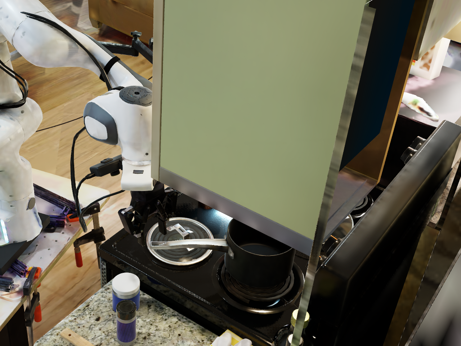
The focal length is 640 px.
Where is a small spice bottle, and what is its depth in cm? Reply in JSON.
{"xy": [125, 328], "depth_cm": 143.9}
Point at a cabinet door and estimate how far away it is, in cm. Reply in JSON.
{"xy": [155, 164], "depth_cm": 102.0}
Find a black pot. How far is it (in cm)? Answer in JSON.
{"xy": [265, 256], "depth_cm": 150.0}
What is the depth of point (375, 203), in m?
1.429
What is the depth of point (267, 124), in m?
0.854
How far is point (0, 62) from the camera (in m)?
1.426
